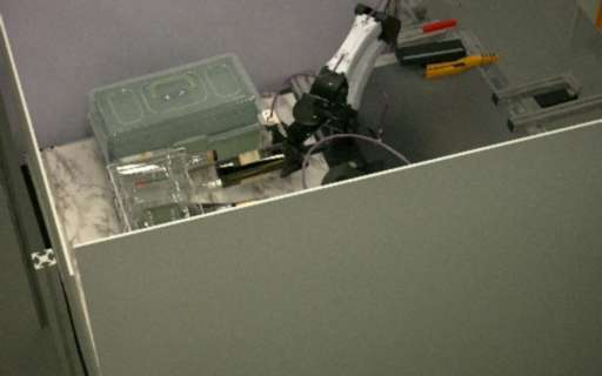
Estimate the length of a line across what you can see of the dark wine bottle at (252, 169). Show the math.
Real span ~ 7.3 cm
Edge pixels: (247, 152), (255, 180)
Apparent span = sqrt((255 - 247)**2 + (180 - 152)**2) = 29 px
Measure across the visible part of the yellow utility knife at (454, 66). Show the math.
Real span ~ 24.9 cm
Edge pixels: (417, 74), (498, 57)
Apparent span = sqrt((498 - 417)**2 + (74 - 57)**2) = 83 px
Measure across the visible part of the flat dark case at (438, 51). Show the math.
Real span ~ 20.2 cm
Edge pixels: (396, 58), (464, 47)
Apparent span = sqrt((464 - 396)**2 + (58 - 47)**2) = 69 px
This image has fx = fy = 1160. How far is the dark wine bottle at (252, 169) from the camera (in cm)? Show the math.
Distance from the camera = focal length * real span / apparent span = 1160 * 7.3 / 29 = 292.0 cm
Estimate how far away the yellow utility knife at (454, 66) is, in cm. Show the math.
Distance from the camera = focal length * real span / apparent span = 1160 * 24.9 / 83 = 348.0 cm
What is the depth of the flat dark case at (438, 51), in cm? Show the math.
Distance from the camera = focal length * real span / apparent span = 1160 * 20.2 / 69 = 339.6 cm
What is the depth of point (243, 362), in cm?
204.7
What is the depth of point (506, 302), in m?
2.196
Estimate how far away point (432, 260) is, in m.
2.004
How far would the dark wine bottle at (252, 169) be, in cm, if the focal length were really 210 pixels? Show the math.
Distance from the camera = focal length * real span / apparent span = 210 * 7.3 / 29 = 52.9 cm
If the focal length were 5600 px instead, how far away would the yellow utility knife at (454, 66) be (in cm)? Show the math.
Distance from the camera = focal length * real span / apparent span = 5600 * 24.9 / 83 = 1680.0 cm
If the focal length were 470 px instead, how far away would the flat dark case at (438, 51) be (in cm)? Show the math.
Distance from the camera = focal length * real span / apparent span = 470 * 20.2 / 69 = 137.6 cm
